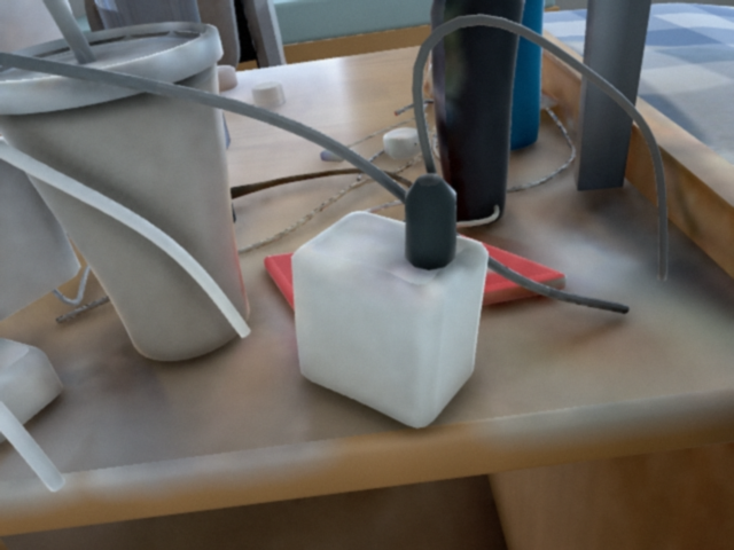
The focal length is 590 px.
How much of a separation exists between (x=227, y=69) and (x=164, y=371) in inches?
17.56

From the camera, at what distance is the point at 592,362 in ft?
0.708

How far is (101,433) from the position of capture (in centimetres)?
21.6

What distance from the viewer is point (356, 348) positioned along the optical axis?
0.637 ft

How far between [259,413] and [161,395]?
0.044m

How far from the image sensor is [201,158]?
204mm

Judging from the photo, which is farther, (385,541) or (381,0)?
(381,0)

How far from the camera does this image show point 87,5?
778 mm

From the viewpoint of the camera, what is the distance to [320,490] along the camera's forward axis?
20.7 centimetres

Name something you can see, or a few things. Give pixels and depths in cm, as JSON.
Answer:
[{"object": "dark grey cord", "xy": [240, 108], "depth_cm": 16.4}, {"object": "white charger", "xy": [381, 317], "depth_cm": 17.9}]

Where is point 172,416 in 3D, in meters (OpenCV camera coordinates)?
(-0.073, 0.053, 0.219)

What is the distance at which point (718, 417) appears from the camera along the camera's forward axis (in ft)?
0.652

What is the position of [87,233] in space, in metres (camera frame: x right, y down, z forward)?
(-0.097, -0.015, 0.204)

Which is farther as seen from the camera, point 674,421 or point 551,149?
point 551,149

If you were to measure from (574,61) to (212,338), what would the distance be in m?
0.169

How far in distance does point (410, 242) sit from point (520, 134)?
0.789 feet

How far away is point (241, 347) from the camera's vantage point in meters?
0.248

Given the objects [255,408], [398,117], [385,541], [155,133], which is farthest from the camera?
[385,541]
